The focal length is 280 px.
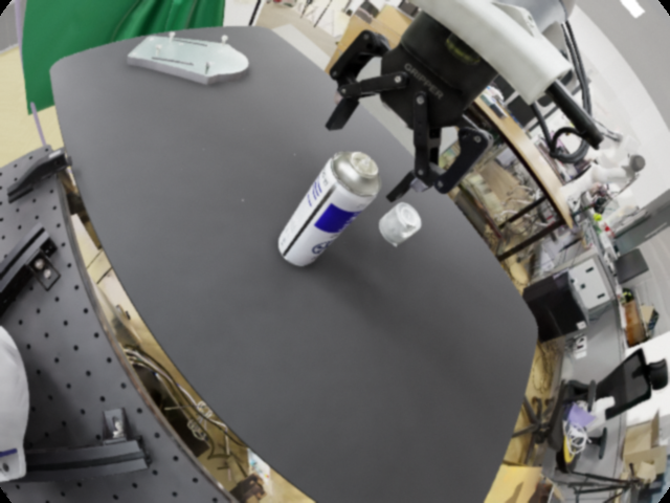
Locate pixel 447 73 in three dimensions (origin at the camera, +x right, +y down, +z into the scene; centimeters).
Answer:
(7.2, -11.4, 14.7)

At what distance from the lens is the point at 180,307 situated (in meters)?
0.290

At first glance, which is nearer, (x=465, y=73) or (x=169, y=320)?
(x=465, y=73)

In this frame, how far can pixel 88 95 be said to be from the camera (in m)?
0.325

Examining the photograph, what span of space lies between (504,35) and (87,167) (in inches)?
18.96

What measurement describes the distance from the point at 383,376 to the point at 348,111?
13.44 inches

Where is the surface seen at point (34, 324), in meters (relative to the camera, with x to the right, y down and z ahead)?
(-0.325, 0.079, 0.172)

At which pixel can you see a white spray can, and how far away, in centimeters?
(328,212), 28.5 centimeters

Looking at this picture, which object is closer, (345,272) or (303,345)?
(303,345)

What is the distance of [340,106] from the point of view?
0.236 meters

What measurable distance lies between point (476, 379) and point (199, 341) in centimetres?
47.9

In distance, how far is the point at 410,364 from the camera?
1.323ft

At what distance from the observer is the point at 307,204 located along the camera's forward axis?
11.91 inches

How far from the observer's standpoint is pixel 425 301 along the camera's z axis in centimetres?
47.6

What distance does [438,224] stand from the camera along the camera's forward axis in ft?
1.966

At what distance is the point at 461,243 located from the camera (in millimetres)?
614

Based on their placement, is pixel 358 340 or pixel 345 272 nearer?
pixel 358 340

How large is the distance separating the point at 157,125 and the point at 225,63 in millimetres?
241
